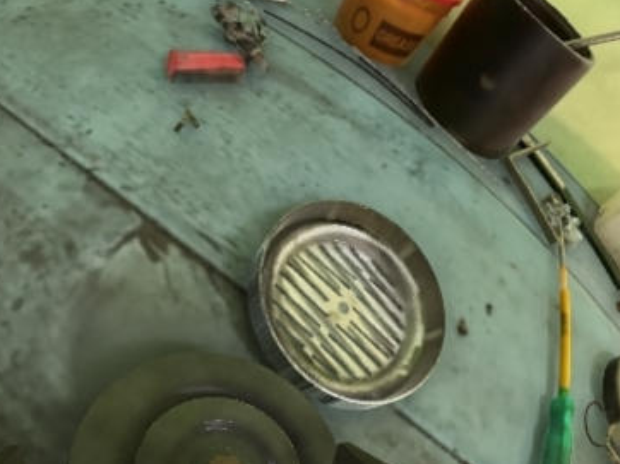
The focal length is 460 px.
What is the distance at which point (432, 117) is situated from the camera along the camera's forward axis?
404 mm

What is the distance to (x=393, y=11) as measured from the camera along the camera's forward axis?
0.368 metres

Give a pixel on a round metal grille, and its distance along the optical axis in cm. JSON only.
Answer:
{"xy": [336, 223], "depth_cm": 27.8}

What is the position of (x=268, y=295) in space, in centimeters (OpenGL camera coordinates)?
(-2.2, -3.4, -24.3)

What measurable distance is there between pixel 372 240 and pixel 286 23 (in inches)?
9.03

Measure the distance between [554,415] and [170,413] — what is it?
0.275m

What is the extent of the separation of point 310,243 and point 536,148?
319 millimetres

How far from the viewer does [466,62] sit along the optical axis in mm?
358

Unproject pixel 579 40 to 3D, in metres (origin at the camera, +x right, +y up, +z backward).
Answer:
(0.253, 0.172, -0.345)

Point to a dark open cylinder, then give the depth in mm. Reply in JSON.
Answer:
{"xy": [490, 96], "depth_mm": 357}

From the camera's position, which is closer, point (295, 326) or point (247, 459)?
point (247, 459)

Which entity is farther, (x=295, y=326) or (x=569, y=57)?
(x=569, y=57)

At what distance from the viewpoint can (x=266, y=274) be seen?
24.4 centimetres

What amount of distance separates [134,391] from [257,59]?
0.875 ft

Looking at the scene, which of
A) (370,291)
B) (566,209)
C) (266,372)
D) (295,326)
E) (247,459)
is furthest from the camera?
(566,209)

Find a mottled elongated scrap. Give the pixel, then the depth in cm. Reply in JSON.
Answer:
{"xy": [233, 14], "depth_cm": 35.2}

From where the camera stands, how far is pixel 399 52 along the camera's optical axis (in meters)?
0.408

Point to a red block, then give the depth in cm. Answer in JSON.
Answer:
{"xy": [232, 65], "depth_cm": 30.6}

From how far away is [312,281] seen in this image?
0.259 m

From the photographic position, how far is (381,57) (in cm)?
41.3

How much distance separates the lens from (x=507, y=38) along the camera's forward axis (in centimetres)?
32.1
